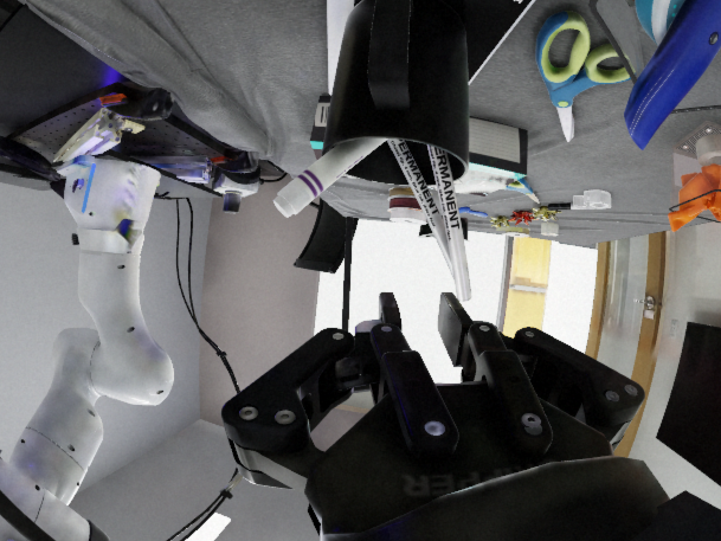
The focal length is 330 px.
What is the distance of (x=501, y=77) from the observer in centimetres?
23.9

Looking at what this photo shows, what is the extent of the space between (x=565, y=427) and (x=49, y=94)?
55.8 cm

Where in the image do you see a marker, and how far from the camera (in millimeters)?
(340, 154), 164 millimeters

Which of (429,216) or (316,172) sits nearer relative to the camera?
(316,172)

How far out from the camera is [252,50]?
234 mm

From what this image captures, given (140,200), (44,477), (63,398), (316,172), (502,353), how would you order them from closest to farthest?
(502,353) < (316,172) < (44,477) < (63,398) < (140,200)

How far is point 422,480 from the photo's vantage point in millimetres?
61

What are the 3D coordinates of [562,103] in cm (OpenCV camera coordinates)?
(18.4, -15.2, 23.3)

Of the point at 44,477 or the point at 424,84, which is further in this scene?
the point at 44,477

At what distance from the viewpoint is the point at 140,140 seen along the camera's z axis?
1.371 ft

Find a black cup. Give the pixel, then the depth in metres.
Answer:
(397,77), 0.114 metres

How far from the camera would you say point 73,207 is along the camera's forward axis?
377 mm

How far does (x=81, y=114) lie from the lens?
0.964 ft

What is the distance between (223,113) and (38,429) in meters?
0.476

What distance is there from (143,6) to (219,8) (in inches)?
2.51

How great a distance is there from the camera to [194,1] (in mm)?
161

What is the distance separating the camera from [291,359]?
10.1cm

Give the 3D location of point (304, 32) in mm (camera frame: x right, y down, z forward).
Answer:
(-43, -190, 212)

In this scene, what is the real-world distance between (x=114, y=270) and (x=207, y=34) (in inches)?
14.46
